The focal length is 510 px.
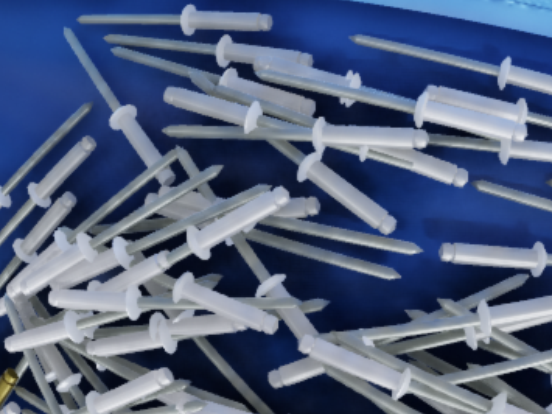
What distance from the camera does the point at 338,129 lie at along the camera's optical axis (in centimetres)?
8.0

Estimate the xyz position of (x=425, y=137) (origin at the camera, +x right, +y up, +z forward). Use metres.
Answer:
(0.023, 0.011, 0.076)

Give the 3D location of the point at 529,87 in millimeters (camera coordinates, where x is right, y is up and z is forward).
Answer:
(44, 21, 80)

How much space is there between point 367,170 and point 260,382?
43 mm

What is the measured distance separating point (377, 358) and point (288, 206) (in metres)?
0.028

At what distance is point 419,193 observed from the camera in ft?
0.283

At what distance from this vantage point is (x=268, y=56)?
0.087 m

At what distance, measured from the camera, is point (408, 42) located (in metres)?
0.089

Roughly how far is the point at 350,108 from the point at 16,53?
0.080 meters

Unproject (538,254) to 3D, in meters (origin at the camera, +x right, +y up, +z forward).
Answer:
(0.043, -0.009, 0.077)

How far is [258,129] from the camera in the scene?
0.277 feet

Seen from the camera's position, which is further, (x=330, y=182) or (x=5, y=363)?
(x=5, y=363)

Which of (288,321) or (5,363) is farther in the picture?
(5,363)

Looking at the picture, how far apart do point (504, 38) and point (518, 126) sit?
2.3 cm

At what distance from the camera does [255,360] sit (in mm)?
90

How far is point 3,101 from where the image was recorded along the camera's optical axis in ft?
0.352

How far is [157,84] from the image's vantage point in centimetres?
9.9

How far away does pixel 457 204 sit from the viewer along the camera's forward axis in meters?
0.085

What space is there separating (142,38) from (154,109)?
15 millimetres

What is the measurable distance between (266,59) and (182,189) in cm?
2.6
